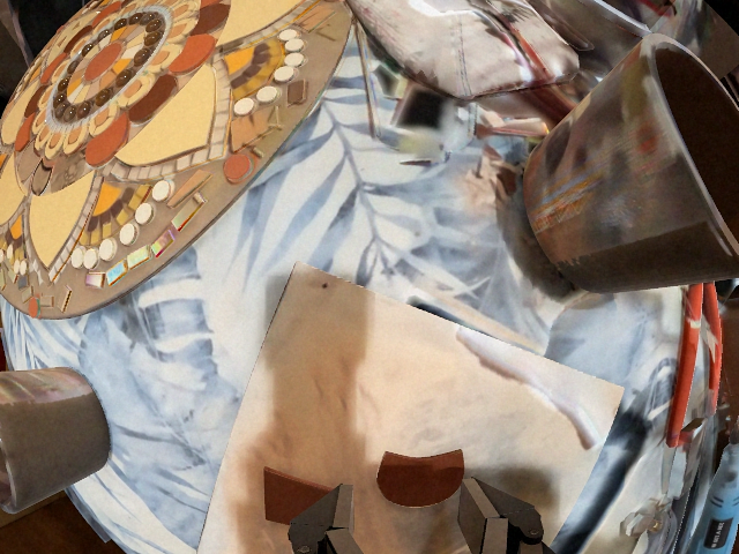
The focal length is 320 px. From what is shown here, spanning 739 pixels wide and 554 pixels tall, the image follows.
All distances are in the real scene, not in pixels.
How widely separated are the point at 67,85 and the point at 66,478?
358 millimetres

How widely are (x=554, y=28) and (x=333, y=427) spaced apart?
0.323 metres

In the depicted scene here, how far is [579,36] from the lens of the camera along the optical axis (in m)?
0.171

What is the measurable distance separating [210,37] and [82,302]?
0.731 feet

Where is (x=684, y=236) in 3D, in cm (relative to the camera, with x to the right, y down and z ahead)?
(11.3, -1.5, 7.7)

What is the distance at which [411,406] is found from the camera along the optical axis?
15.9cm

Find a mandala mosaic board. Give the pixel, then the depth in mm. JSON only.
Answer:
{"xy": [152, 215], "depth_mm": 171}

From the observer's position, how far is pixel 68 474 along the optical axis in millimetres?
108

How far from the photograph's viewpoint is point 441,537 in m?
0.147

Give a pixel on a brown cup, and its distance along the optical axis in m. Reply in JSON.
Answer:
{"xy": [640, 195], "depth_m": 0.088}

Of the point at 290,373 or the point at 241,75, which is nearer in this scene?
the point at 290,373

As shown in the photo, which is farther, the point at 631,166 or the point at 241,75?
the point at 241,75

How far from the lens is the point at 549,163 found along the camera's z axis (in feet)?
0.476

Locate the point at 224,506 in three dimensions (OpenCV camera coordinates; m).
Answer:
(-0.087, 0.138, 0.148)

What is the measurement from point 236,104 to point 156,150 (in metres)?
0.063

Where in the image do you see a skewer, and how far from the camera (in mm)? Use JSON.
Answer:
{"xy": [364, 57], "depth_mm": 190}

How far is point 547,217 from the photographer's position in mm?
155

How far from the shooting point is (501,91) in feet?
0.612

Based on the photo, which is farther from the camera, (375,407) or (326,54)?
(326,54)

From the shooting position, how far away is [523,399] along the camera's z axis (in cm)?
15.9
